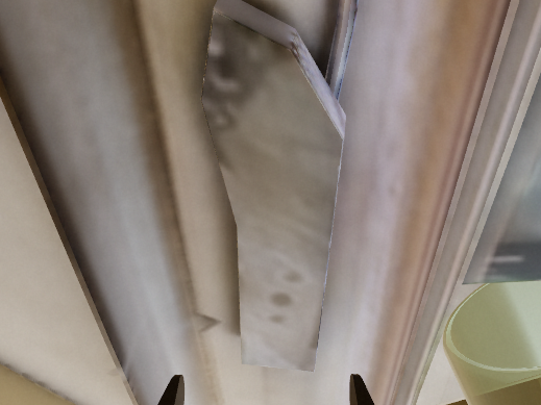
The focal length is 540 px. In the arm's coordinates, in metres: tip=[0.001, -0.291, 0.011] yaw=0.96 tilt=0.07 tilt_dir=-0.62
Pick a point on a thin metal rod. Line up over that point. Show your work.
Thin metal rod: pixel (340, 42)
Where the gripper would land: (269, 260)
Offset right in the image ≈ 0.013 m
Offset up in the image ≈ 0.051 m
Image right, in the arm's axes = (cos(yaw), sin(yaw)) = (cos(0.96), sin(0.96)) = (0.574, 0.819)
Image up, in the arm's axes = (-sin(yaw), cos(yaw)) = (-0.819, 0.574)
Move = offset right × image right + offset up × image up = 0.013 × (0.574, 0.819) + 0.051 × (-0.819, 0.574) = (-0.034, 0.040) m
New position = tip + move = (0.001, -0.291) + (-0.034, 0.040) = (-0.033, -0.251) m
Distance to move = √((-0.034)² + 0.040²) = 0.052 m
Lined up already (within 0.02 m)? 0.052 ≥ 0.02, so no
